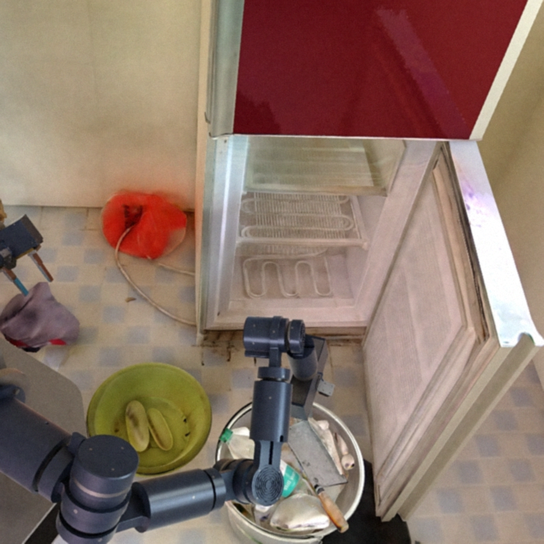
How far does the red plastic bag near [155, 241] sit from the spot at [40, 317]? No need to be exact.
0.4 m

Which is farther away in this picture, the steel cleaver near [328, 470] or the red plastic bag near [155, 241]?
the red plastic bag

Measured from the camera, is the spot at [411, 240] farther than the spot at [346, 57]?
yes

What depth would a depth sensor at the camera report for the white fridge door near [414, 358]? No need to be exact.
1.4 m

Distance of the grey cloth near [23, 325] from the lens? No need to be exact.
1.9 m

Tell me the distance between the camera and the long cream-white slab near [328, 440]. No need to be exact.
1.6 m

The spot at [321, 483] further away than the spot at [108, 224]?
no

